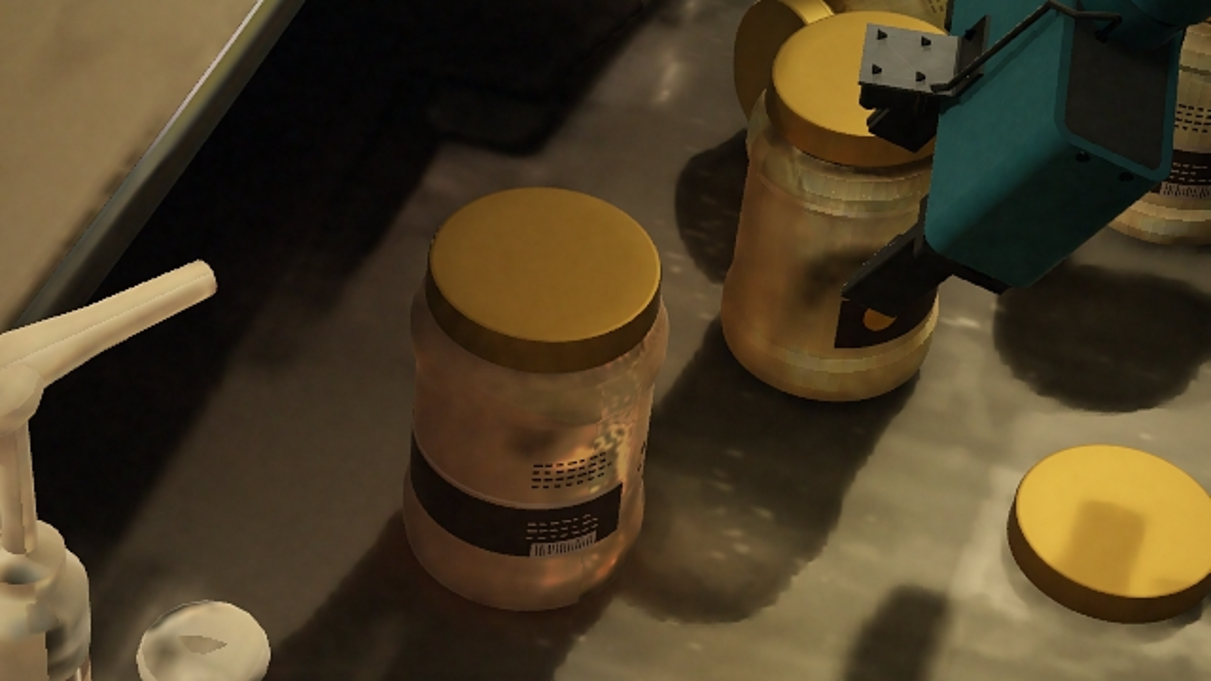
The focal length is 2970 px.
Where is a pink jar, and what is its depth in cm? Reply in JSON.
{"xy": [566, 521], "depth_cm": 118.5}
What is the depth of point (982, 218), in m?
1.019
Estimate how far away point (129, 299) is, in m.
0.771
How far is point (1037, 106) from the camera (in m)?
0.992
